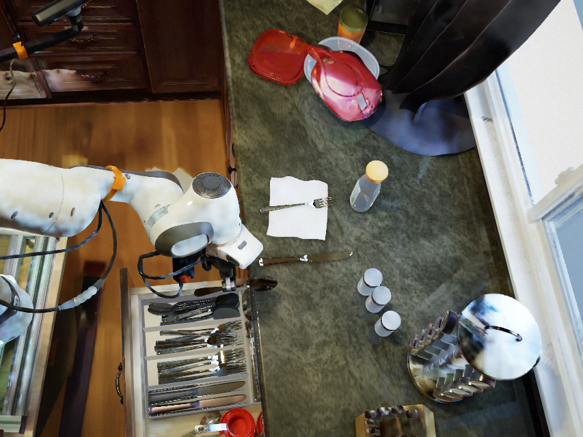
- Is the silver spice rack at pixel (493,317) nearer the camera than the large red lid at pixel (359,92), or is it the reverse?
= silver spice rack
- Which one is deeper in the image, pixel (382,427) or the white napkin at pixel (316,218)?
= white napkin at pixel (316,218)
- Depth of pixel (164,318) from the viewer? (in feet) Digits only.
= 5.3
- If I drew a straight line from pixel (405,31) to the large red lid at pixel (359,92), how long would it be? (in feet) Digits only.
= 1.0
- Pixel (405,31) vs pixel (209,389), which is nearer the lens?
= pixel (209,389)
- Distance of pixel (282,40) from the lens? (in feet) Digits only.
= 5.9
